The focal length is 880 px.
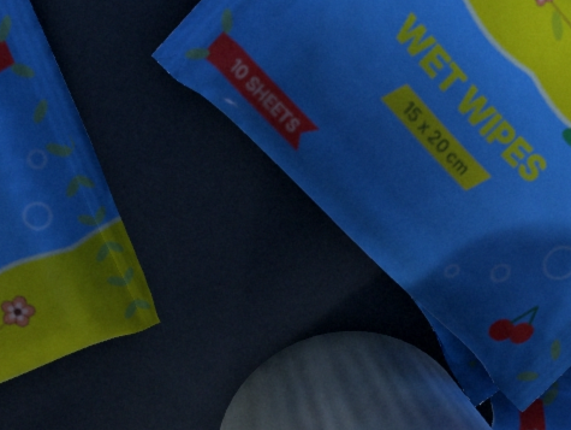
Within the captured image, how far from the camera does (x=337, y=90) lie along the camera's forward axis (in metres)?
0.195

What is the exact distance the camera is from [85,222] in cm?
21.6

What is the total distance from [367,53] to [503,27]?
0.102 feet

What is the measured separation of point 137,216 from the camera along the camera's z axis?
0.223 metres

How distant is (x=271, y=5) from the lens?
0.194m

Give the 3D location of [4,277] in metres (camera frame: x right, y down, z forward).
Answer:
(-0.067, 0.015, 0.208)

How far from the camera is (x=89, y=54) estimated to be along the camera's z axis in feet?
0.701

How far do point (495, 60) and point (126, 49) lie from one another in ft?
0.287

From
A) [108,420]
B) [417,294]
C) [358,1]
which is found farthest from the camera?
[108,420]

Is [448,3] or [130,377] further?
[130,377]

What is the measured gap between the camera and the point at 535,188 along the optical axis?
0.674 ft

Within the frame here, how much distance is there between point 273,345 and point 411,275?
0.046 m

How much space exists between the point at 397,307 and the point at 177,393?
2.50 inches

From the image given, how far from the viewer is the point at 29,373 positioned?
9.03 inches

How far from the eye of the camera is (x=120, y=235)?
223 mm

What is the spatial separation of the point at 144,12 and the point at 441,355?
0.119 metres

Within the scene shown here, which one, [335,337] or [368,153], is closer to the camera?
[368,153]

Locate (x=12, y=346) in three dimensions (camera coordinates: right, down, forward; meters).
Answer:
(-0.067, 0.032, 0.214)

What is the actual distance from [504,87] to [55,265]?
11.3 centimetres

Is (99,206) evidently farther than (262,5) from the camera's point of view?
Yes

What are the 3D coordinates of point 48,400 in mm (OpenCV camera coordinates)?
(-63, 49, 231)

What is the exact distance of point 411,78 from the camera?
19.7cm

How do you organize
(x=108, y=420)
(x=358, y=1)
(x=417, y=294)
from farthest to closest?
(x=108, y=420) > (x=417, y=294) > (x=358, y=1)
